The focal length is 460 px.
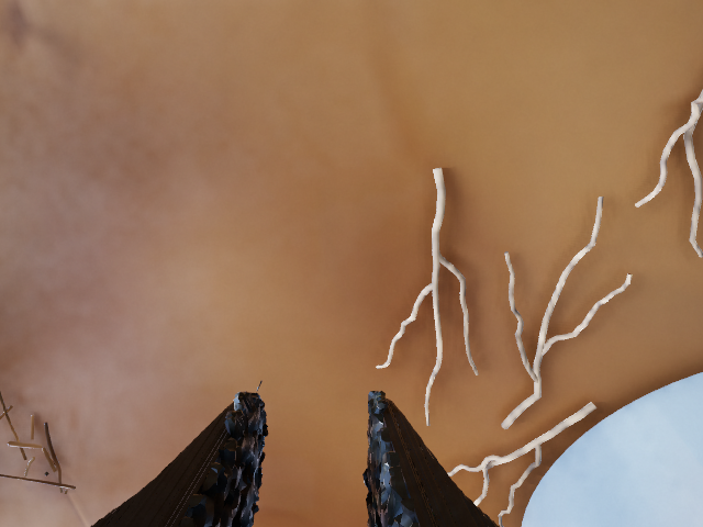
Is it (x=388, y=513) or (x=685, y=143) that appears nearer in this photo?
(x=388, y=513)

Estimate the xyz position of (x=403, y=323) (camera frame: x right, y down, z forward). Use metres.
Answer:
(0.025, 0.028, 0.218)

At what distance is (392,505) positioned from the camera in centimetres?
6.4

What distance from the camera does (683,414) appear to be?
0.210 metres

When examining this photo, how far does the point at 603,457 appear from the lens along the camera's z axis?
22.5cm

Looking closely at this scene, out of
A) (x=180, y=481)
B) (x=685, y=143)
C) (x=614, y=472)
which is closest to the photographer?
(x=180, y=481)

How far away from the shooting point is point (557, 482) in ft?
0.802

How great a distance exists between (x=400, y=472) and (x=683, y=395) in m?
0.214

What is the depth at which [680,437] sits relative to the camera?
20.3 cm

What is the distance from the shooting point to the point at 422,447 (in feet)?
0.235

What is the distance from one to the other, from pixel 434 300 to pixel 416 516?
0.159 m

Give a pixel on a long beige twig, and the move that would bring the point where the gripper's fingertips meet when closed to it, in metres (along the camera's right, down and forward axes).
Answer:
(441, 215), offset (0.045, -0.052, 0.096)

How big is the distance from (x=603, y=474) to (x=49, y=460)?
12.13 inches

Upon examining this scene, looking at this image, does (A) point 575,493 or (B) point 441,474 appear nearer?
(B) point 441,474

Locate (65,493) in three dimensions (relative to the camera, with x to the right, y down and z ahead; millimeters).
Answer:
(-182, 147, 292)

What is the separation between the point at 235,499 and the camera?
73mm

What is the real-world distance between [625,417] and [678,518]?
0.172ft

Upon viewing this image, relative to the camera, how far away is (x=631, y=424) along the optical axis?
0.736ft
